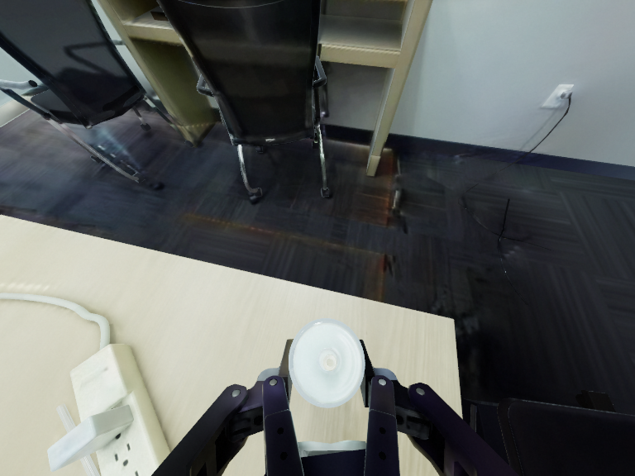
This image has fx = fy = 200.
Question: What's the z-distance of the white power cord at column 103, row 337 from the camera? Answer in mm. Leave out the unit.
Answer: 285

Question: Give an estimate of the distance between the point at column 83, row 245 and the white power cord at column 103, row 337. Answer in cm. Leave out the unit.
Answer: 20.4

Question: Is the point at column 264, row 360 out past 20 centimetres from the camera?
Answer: Yes

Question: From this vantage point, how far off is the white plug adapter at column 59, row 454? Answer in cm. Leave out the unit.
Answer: 18.6

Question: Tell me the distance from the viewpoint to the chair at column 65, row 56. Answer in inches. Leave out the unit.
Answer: 34.9

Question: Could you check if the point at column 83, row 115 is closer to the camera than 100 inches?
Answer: Yes

